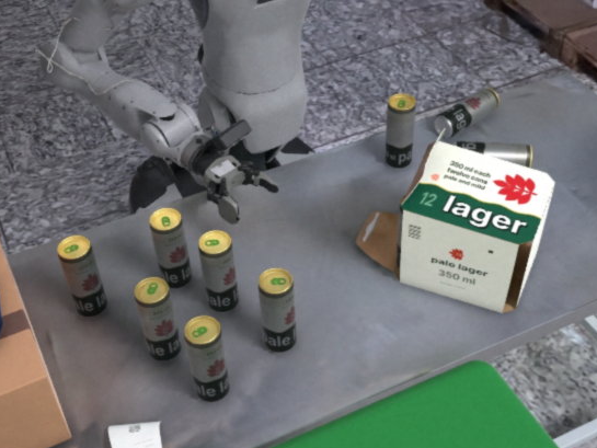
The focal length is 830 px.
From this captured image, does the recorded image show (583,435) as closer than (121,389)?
No

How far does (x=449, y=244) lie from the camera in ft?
4.58

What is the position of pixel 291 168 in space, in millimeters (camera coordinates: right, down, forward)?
(-14, -118, 1756)

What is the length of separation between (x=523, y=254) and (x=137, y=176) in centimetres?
132.9

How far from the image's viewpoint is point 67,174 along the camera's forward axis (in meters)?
3.08

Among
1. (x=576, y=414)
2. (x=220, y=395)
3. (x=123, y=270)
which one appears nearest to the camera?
(x=220, y=395)

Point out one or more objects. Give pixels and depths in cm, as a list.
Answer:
- can (179, 275): 149.1 cm
- white paper receipt (131, 446): 126.4 cm

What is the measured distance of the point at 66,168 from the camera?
3.11 meters

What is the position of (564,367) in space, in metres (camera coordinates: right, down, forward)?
(0.761, 0.410, 2.390)

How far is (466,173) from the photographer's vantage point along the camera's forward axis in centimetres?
144.8

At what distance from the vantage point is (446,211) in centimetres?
138.2

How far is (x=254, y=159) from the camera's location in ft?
7.72

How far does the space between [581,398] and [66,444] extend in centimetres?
153.9

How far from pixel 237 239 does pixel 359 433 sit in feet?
2.72

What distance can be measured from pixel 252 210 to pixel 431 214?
423 millimetres

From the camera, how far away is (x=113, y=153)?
316.2 cm

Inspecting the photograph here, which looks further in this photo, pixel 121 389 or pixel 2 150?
pixel 2 150

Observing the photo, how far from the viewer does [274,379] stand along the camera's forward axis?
4.493ft
